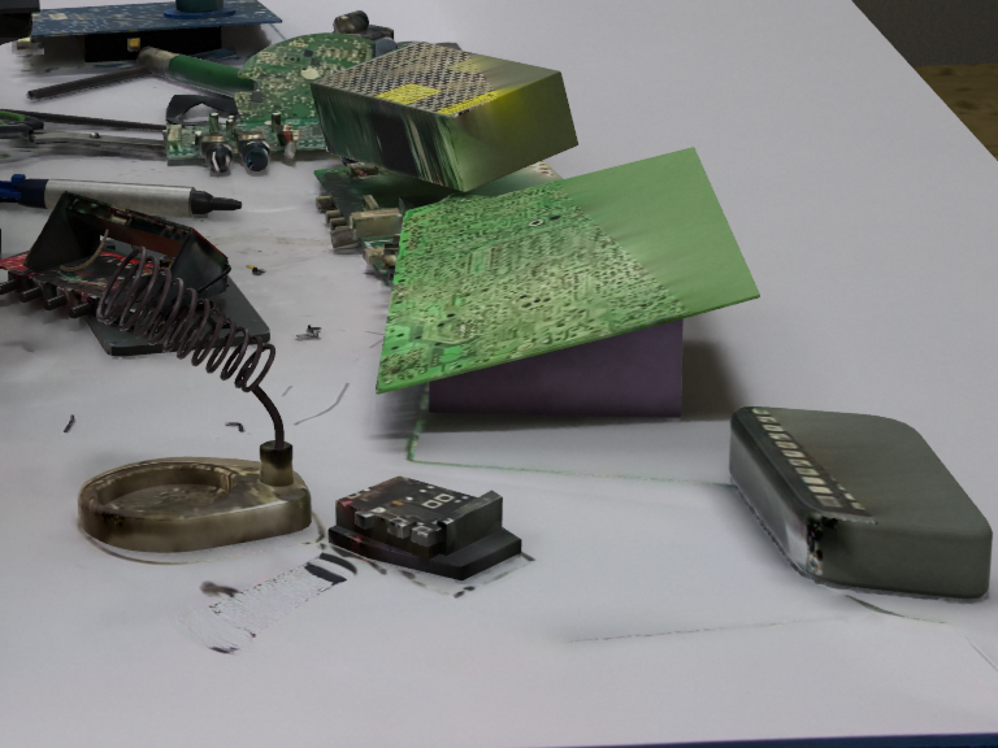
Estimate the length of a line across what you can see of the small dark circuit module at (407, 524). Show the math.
Physical size ≈ 8.3 cm
Opposite edges: (335, 513), (522, 542)
Size in the image = √((522 − 335)² + (542 − 513)²) = 189 px
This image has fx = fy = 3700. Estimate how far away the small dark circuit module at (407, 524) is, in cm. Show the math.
Depth = focal length × physical size ÷ size in the image = 3700 × 8.3 ÷ 189 = 162.5 cm
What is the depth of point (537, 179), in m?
2.09
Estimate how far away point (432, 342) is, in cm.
175.7
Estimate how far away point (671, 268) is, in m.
1.76
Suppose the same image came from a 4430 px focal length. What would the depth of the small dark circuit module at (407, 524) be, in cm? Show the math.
Depth = focal length × physical size ÷ size in the image = 4430 × 8.3 ÷ 189 = 194.5 cm
